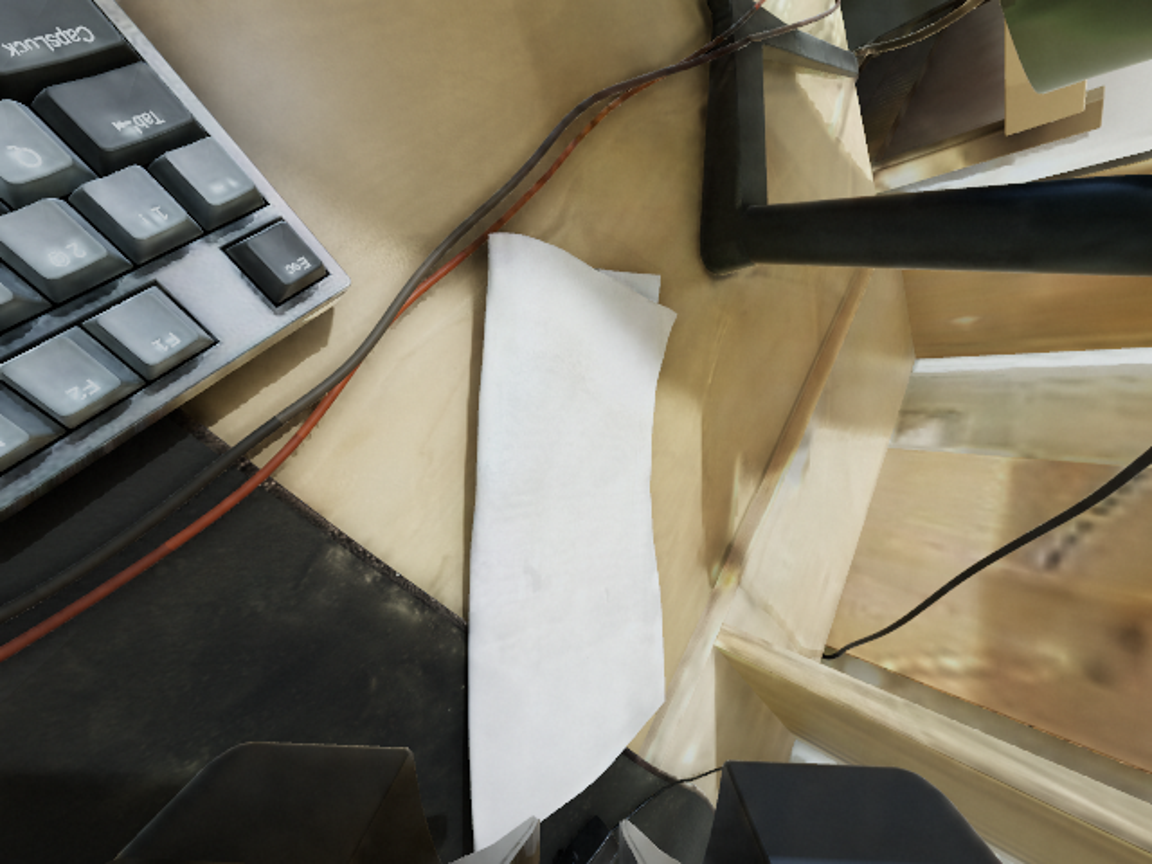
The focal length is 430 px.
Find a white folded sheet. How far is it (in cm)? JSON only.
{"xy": [546, 519], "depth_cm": 22.0}
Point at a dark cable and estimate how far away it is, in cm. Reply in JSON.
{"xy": [119, 546], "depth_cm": 12.8}
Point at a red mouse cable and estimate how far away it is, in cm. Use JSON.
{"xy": [20, 645], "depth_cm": 11.8}
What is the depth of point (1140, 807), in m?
0.19
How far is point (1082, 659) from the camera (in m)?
0.39
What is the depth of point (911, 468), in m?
0.59
